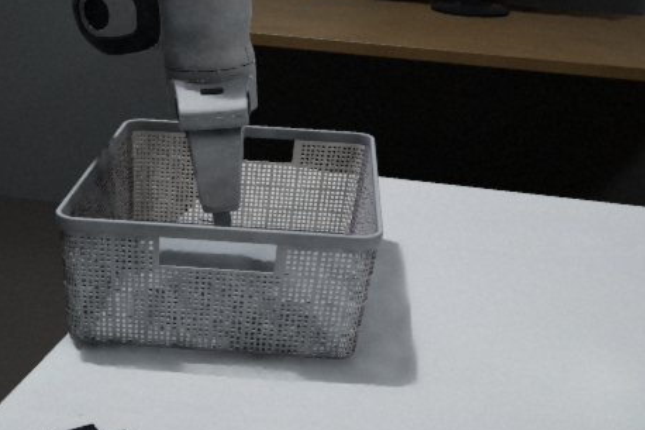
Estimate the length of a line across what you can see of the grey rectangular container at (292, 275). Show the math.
Actual size: about 28.8 cm
Edges: (60, 227), (377, 247)
Size in the image = sqrt((377 - 60)^2 + (247 - 227)^2) = 318 px
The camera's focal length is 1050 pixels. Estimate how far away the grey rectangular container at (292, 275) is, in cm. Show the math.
Distance = focal length * actual size / size in the image = 1050 * 28.8 / 318 = 95.1 cm
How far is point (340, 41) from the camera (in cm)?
222.4
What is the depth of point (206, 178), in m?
0.960
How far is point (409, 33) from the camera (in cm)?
234.6
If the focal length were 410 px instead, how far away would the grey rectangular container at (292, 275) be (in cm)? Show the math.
Distance = focal length * actual size / size in the image = 410 * 28.8 / 318 = 37.1 cm
